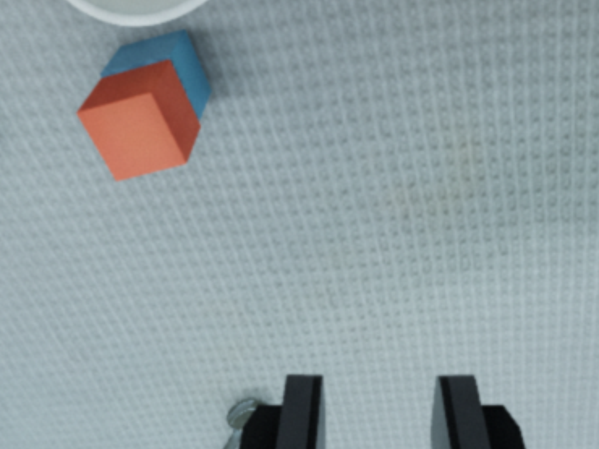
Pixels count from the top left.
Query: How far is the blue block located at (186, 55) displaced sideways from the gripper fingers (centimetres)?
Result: left: 8.6 centimeters
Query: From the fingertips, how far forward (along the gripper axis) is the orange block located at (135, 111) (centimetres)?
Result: 17.6 centimeters
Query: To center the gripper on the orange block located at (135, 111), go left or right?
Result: left
